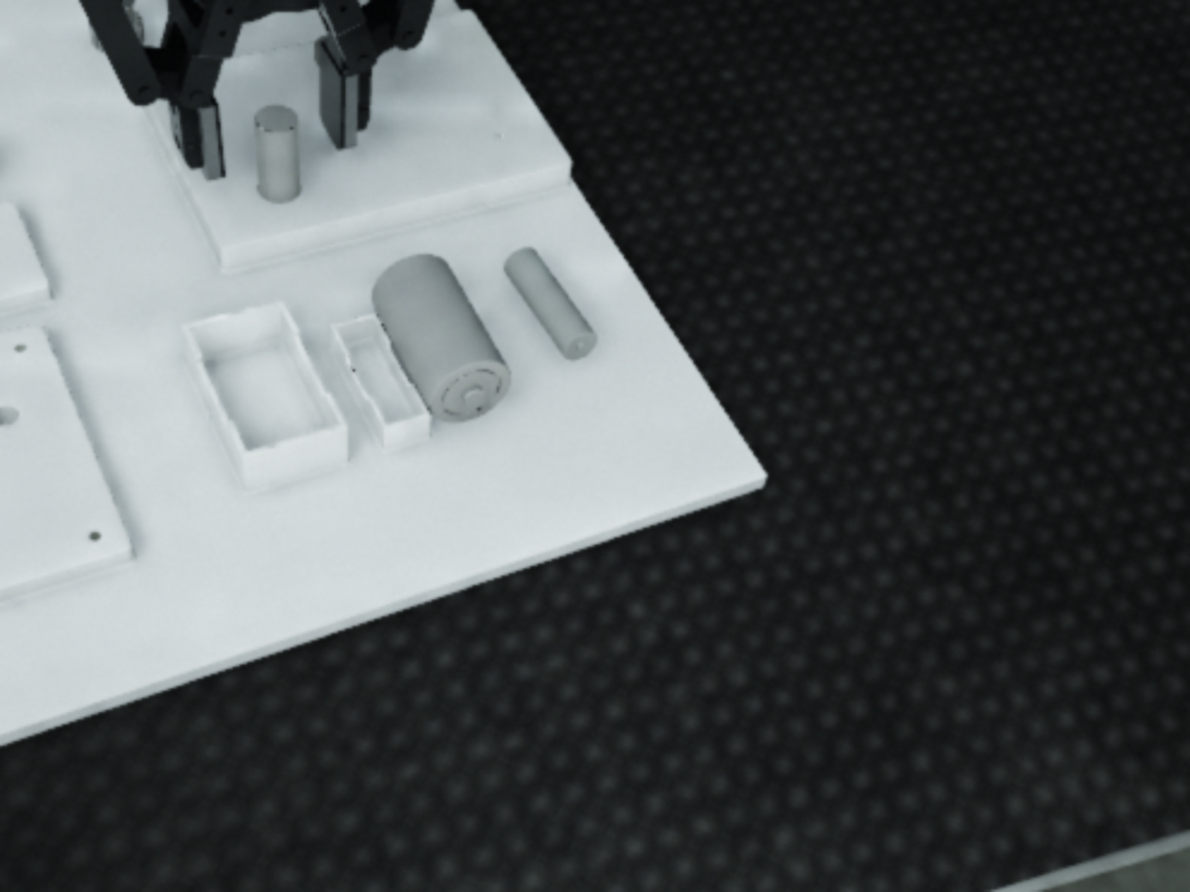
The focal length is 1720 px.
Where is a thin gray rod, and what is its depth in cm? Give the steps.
Location: (560, 315)
Opposite edges: (513, 253), (586, 354)
Size in pixels = sqrt((586 - 513)**2 + (354 - 253)**2) = 125 px
Actual size ~ 5.1 cm
Depth = focal length * actual size / size in pixels = 1720 * 5.1 / 125 = 70.2 cm
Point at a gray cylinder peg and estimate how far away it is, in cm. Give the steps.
Location: (281, 118)
Opposite edges: (275, 105), (280, 203)
Size in pixels = sqrt((280 - 275)**2 + (203 - 105)**2) = 98 px
Actual size ~ 3.9 cm
Depth = focal length * actual size / size in pixels = 1720 * 3.9 / 98 = 68.4 cm
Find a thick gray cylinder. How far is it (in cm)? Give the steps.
Location: (409, 308)
Opposite edges: (398, 261), (483, 414)
Size in pixels = sqrt((483 - 398)**2 + (414 - 261)**2) = 175 px
Actual size ~ 6.5 cm
Depth = focal length * actual size / size in pixels = 1720 * 6.5 / 175 = 63.9 cm
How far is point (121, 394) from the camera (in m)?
0.627
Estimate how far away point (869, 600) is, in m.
0.626
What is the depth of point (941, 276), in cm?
73.2
